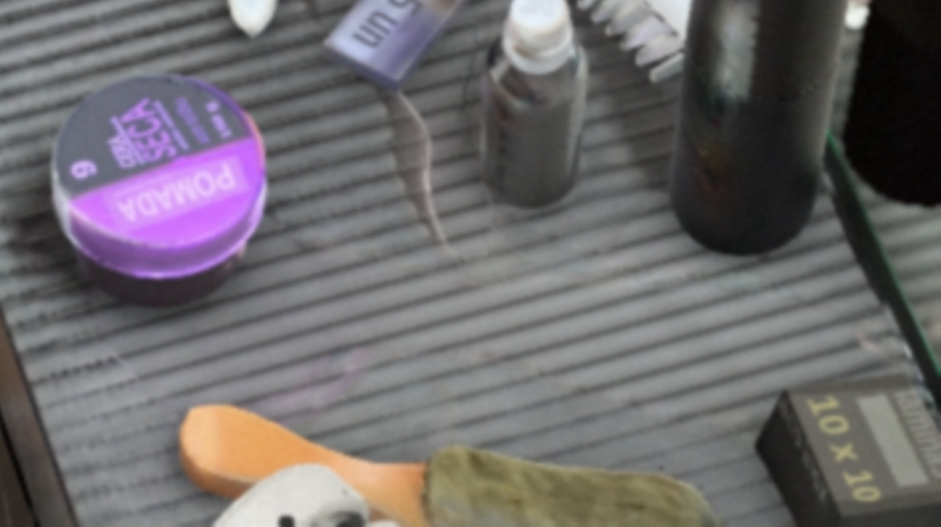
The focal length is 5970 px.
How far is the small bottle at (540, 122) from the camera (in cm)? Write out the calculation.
Actual size ≈ 3.5 cm
Edges: (482, 118), (583, 125)
Size in the image = √((583 - 482)² + (125 - 118)²) = 101 px
Depth = focal length × actual size / size in the image = 5970 × 3.5 / 101 = 206.9 cm
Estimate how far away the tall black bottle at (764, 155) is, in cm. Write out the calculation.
Actual size ≈ 5.1 cm
Edges: (673, 144), (821, 162)
Size in the image = √((821 - 673)² + (162 - 144)²) = 149 px
Depth = focal length × actual size / size in the image = 5970 × 5.1 / 149 = 204.3 cm
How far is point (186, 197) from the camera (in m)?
2.041
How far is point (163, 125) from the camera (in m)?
2.059
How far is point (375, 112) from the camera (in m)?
2.123
